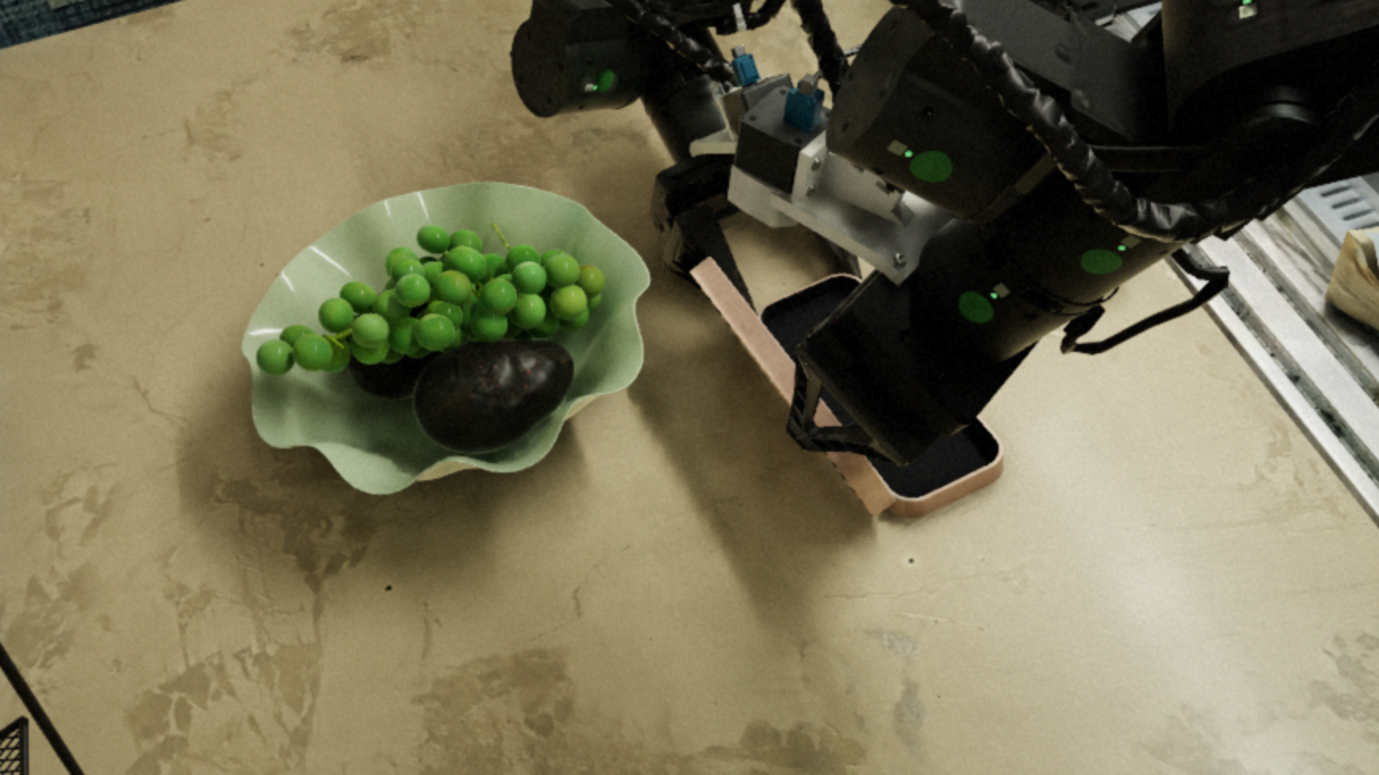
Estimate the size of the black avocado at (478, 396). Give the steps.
Physical size ~ 8.4 cm
Edge pixels: (412, 399), (567, 394)
Apparent size = sqrt((567 - 412)**2 + (399 - 394)**2) = 155 px
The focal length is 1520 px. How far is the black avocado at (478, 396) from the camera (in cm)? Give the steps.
Distance = focal length * physical size / apparent size = 1520 * 8.4 / 155 = 82.4 cm
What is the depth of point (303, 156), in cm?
105.1
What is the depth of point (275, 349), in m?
0.794
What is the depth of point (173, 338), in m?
0.951
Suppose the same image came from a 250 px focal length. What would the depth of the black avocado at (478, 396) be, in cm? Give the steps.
Distance = focal length * physical size / apparent size = 250 * 8.4 / 155 = 13.5 cm
